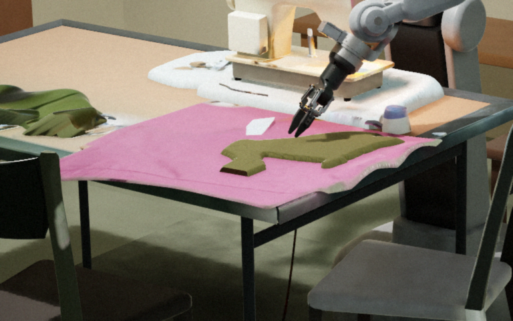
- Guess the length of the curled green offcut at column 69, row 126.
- 0.2 metres.
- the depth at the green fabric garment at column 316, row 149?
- 4.3 metres.
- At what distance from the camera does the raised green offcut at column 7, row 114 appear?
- 4.6 metres.
